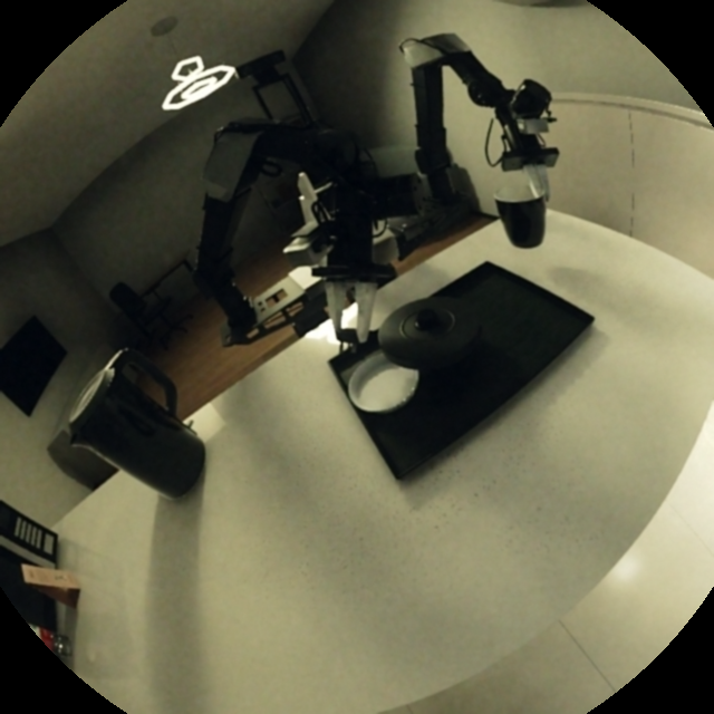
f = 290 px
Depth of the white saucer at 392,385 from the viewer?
about 40.5 cm
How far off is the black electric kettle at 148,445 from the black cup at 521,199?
about 76.0 cm
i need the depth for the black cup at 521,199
about 42.6 cm
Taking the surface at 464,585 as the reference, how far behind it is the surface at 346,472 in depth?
about 14.1 cm
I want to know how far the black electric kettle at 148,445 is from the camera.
about 35.6 cm
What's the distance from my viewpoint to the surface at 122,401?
about 32.9 cm
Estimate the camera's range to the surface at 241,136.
about 29.1 cm
